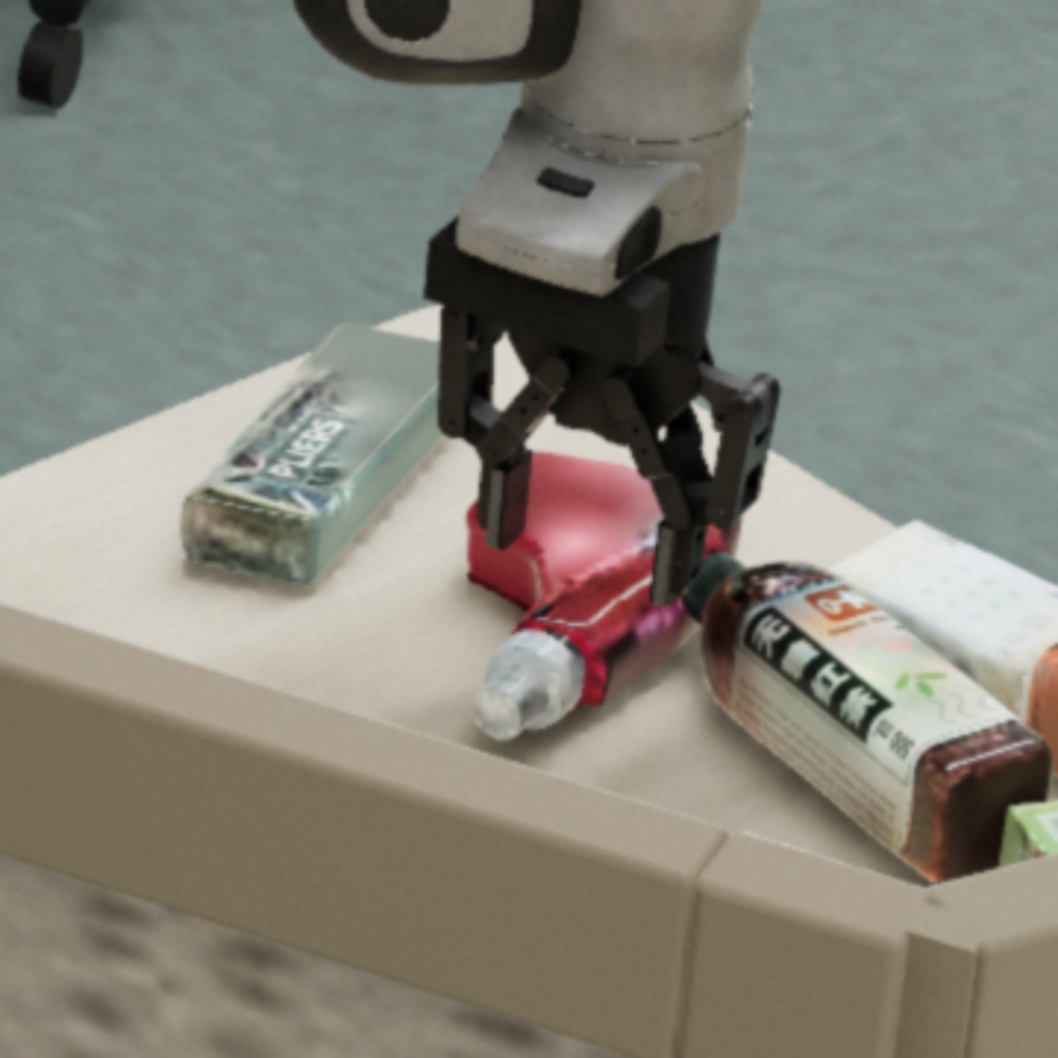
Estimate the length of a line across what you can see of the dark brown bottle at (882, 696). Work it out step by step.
Actual size: about 7.1 cm
Endpoints: (812, 784), (924, 644)
Apparent size = sqrt((924 - 812)^2 + (784 - 644)^2) = 179 px
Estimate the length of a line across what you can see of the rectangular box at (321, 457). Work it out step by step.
Actual size: about 6.4 cm
Endpoints: (264, 408), (379, 508)
Apparent size = sqrt((379 - 264)^2 + (508 - 408)^2) = 152 px
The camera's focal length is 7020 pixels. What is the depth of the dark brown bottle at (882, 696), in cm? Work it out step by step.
Depth = focal length * actual size / apparent size = 7020 * 7.1 / 179 = 278.4 cm
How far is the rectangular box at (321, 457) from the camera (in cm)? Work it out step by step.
Depth = focal length * actual size / apparent size = 7020 * 6.4 / 152 = 295.6 cm
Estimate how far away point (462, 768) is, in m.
1.013
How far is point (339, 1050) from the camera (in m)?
1.050
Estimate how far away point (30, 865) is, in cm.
105.6
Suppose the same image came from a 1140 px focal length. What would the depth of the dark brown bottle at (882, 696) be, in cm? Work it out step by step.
Depth = focal length * actual size / apparent size = 1140 * 7.1 / 179 = 45.2 cm
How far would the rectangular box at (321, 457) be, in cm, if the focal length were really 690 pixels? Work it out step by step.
Depth = focal length * actual size / apparent size = 690 * 6.4 / 152 = 29.1 cm
